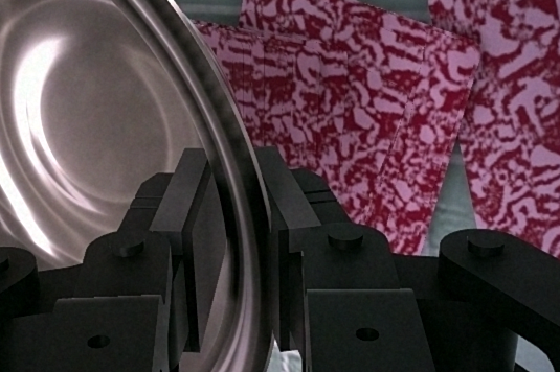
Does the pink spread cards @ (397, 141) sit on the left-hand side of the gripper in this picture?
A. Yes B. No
B. No
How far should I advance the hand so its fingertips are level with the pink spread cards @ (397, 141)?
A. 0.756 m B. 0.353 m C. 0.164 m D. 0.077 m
D. 0.077 m
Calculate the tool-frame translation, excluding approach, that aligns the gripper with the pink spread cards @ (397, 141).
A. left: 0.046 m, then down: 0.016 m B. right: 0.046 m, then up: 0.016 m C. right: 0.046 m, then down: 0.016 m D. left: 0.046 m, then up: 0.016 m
C. right: 0.046 m, then down: 0.016 m
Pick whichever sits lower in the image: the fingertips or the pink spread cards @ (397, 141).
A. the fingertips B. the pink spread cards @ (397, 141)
A. the fingertips
